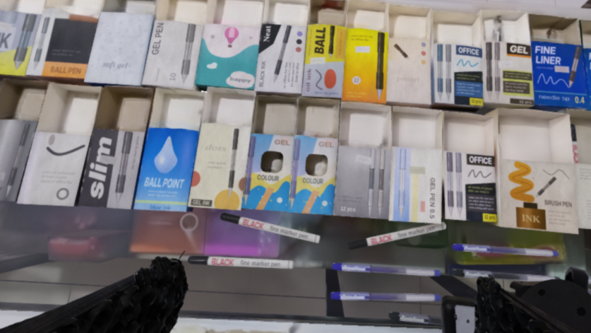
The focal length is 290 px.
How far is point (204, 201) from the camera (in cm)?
36.8
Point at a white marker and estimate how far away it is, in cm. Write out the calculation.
Pixel: (275, 264)
Edge pixels: (208, 260), (292, 264)
Span in pixels = sqrt((292 - 208)^2 + (264 - 260)^2) = 84 px
True span ≈ 10.7 cm
Distance from the camera = focal length * true span / span in pixels = 290 * 10.7 / 84 = 36.9 cm
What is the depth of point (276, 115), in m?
0.415
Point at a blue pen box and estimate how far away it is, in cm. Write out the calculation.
Pixel: (179, 143)
Edge pixels: (163, 210), (177, 88)
Span in pixels = sqrt((177 - 163)^2 + (210 - 88)^2) = 123 px
True span ≈ 16.8 cm
Distance from the camera = focal length * true span / span in pixels = 290 * 16.8 / 123 = 39.6 cm
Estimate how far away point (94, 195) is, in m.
0.359
